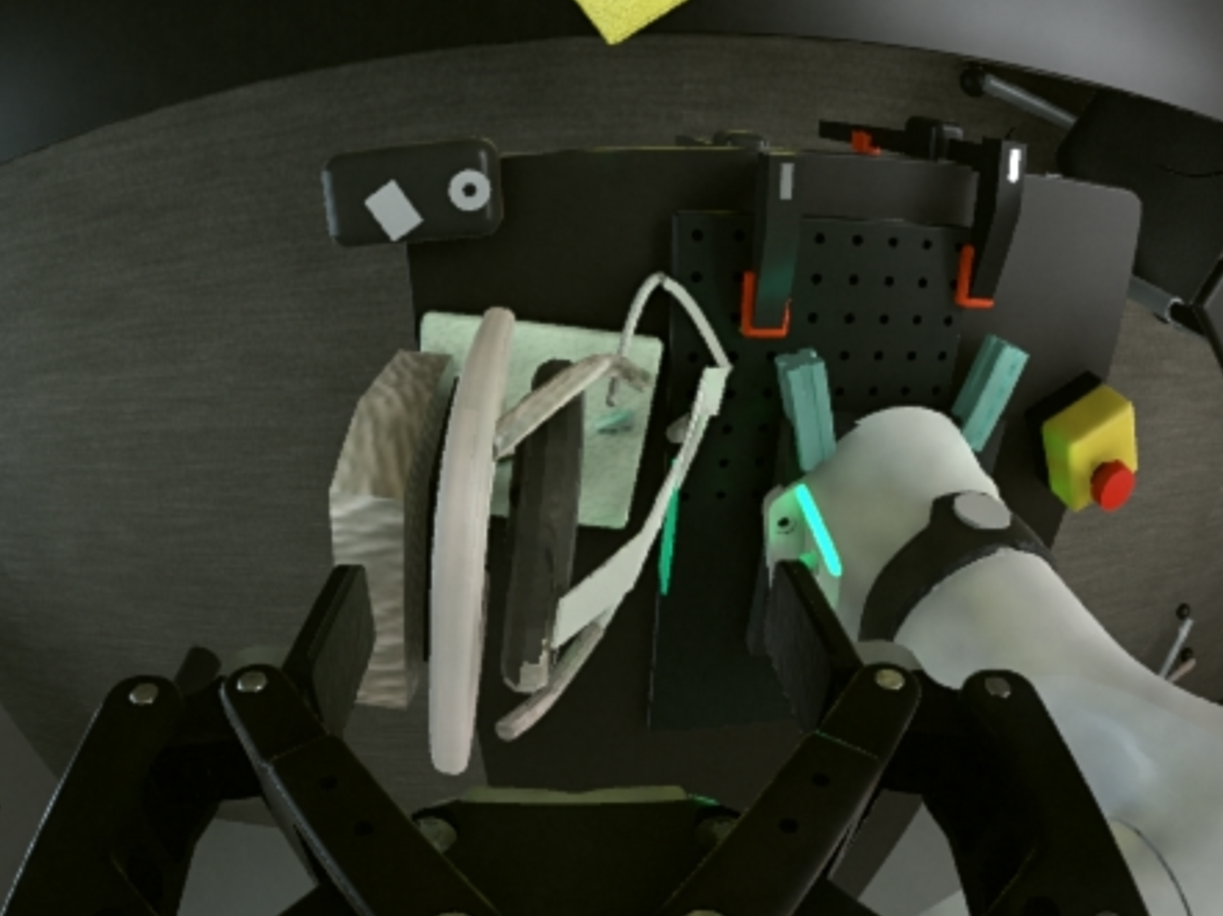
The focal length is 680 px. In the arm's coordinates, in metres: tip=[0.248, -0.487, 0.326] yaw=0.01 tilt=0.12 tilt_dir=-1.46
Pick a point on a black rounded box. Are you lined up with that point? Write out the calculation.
Black rounded box: pixel (446, 175)
Going straight down, the gripper lands at: (559, 273)
Gap right in the picture ~ -0.060 m
Gap up in the picture ~ 0.065 m
Picture right, in the arm's axes = (cos(yaw), sin(yaw)) = (cos(0.01), sin(0.01)) = (1.000, 0.010)
Picture up, in the arm's axes = (-sin(yaw), cos(yaw)) = (-0.010, 1.000)
Move = gap right * picture right + gap up * picture up = -0.060 * (1.000, 0.010) + 0.065 * (-0.010, 1.000) = (-0.061, 0.064) m
New position = tip + move = (0.248, -0.487) + (-0.061, 0.064) = (0.187, -0.423) m
Distance to move = sqrt((-0.061)**2 + 0.064**2) = 0.088 m
Lined up (within 0.02 m)? 0.088 >= 0.02, so no
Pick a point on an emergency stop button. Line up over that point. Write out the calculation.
Emergency stop button: pixel (1097, 430)
Going straight down, the gripper lands at: (559, 273)
Gap right in the picture ~ 0.386 m
Gap up in the picture ~ -0.074 m
Picture right, in the arm's axes = (cos(yaw), sin(yaw)) = (cos(0.01), sin(0.01)) = (1.000, 0.010)
Picture up, in the arm's axes = (-sin(yaw), cos(yaw)) = (-0.010, 1.000)
Move = gap right * picture right + gap up * picture up = 0.386 * (1.000, 0.010) + (-0.074) * (-0.010, 1.000) = (0.387, -0.070) m
New position = tip + move = (0.248, -0.487) + (0.387, -0.070) = (0.635, -0.557) m
Distance to move = sqrt(0.387**2 + (-0.070)**2) = 0.393 m
Lined up already (within 0.02 m)? 0.393 >= 0.02, so no
